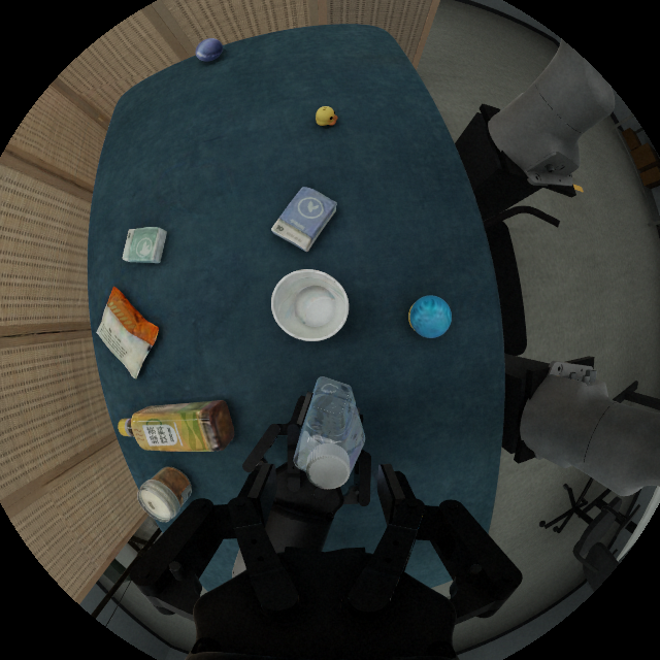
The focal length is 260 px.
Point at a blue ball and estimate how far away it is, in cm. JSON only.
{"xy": [437, 318], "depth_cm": 26.7}
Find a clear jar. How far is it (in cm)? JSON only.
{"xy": [173, 479], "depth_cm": 30.9}
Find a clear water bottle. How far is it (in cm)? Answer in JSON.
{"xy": [328, 407], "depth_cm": 21.1}
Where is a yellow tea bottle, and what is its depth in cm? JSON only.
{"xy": [207, 429], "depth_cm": 27.4}
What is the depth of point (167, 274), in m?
0.326
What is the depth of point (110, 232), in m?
0.322
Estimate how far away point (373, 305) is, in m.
0.326
